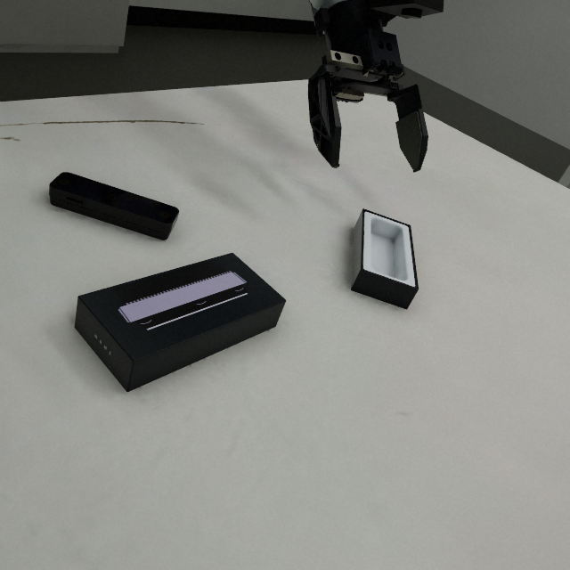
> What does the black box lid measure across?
5.7 cm
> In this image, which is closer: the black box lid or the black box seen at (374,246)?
The black box lid
